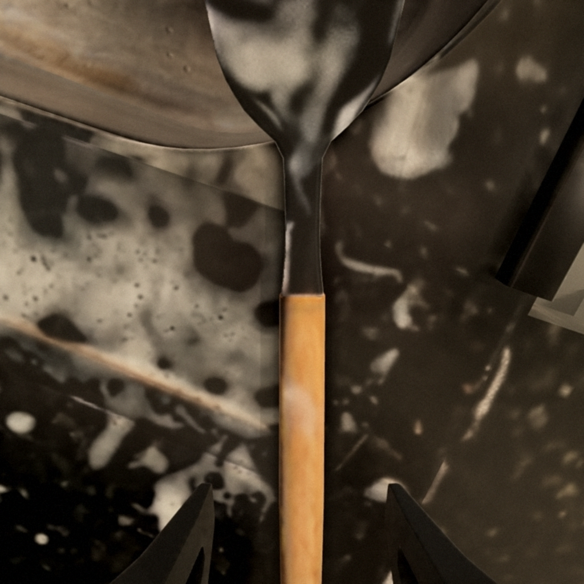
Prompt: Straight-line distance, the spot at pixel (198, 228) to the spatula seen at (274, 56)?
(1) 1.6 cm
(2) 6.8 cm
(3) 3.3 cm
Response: 2

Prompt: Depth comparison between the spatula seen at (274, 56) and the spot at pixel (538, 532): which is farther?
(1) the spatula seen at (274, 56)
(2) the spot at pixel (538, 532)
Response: 2

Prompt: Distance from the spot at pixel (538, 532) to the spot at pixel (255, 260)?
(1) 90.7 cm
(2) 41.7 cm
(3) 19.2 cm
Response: 3

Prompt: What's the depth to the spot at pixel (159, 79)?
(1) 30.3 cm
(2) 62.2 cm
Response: 1

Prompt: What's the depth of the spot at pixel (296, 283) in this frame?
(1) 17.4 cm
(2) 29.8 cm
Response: 1

